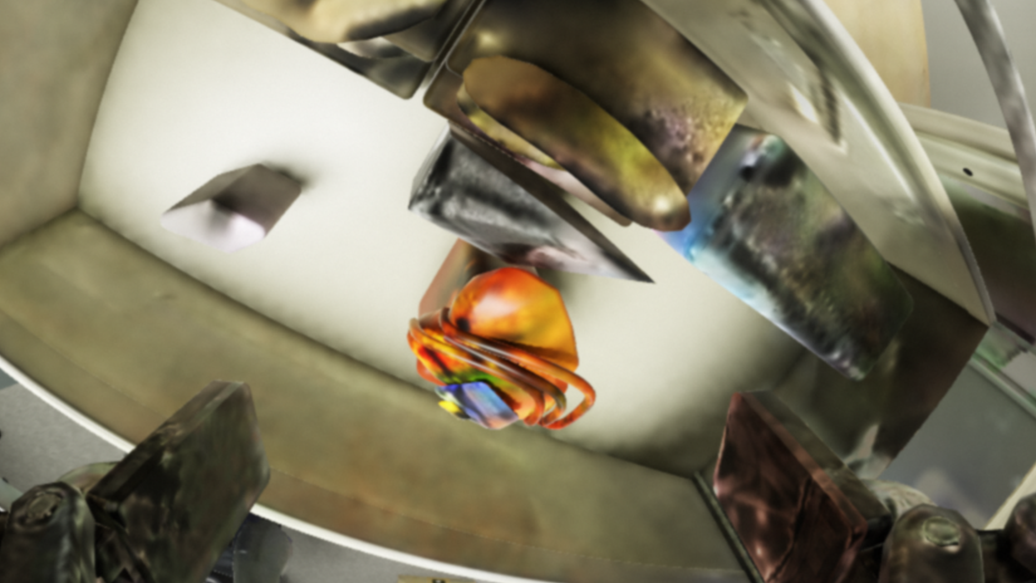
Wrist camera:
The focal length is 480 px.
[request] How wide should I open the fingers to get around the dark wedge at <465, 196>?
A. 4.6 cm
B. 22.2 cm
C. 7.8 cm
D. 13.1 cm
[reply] A
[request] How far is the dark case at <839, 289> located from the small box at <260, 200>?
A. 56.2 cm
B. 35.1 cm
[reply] B
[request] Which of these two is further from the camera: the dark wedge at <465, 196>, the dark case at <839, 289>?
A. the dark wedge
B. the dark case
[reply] B
